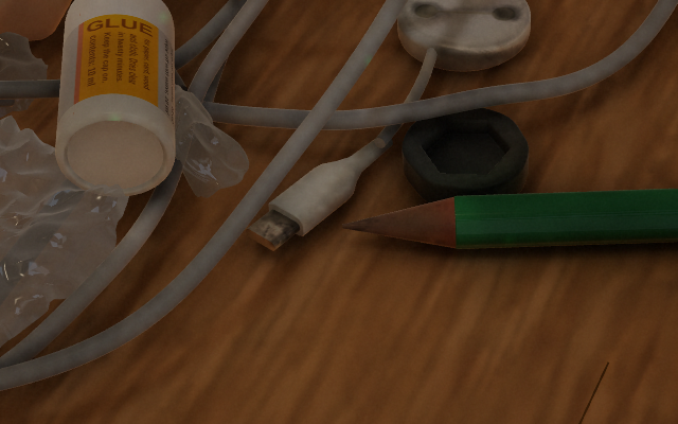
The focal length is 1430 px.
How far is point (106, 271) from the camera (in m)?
0.274
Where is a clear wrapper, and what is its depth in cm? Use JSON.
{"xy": [208, 159], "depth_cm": 30.0}
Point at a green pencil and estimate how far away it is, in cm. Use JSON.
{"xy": [500, 213], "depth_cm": 28.4}
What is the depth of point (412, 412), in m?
0.263
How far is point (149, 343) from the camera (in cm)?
27.9
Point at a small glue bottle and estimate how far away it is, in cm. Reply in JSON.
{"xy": [138, 144], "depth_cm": 27.8}
